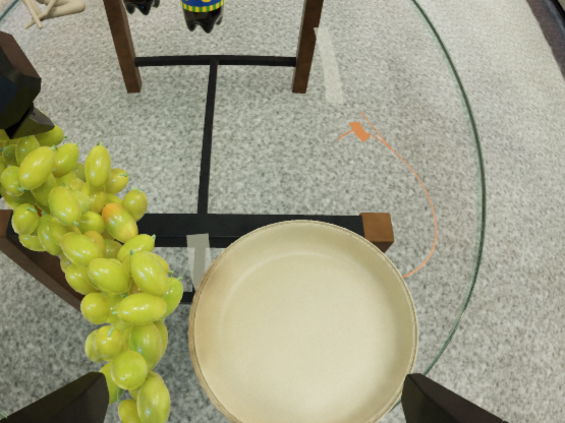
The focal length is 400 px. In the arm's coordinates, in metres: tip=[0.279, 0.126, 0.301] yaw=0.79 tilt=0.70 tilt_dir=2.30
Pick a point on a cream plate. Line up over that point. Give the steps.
Cream plate: at (337, 351)
Where the gripper would land: (244, 405)
Offset right in the image ~ 0.080 m
Offset up in the image ~ 0.047 m
Image right, in the arm's axes = (cos(yaw), sin(yaw)) = (cos(0.79), sin(0.79)) = (0.704, 0.710)
Image up, in the arm's axes = (-sin(yaw), cos(yaw)) = (-0.710, 0.704)
Move = offset right * image right + offset up * image up = 0.080 * (0.704, 0.710) + 0.047 * (-0.710, 0.704) = (0.023, 0.090) m
New position = tip + move = (0.279, 0.126) + (0.023, 0.090) = (0.302, 0.216) m
Length of the move = sqrt(0.023**2 + 0.090**2) = 0.093 m
Lined up already (within 0.02 m)? 0.093 >= 0.02, so no
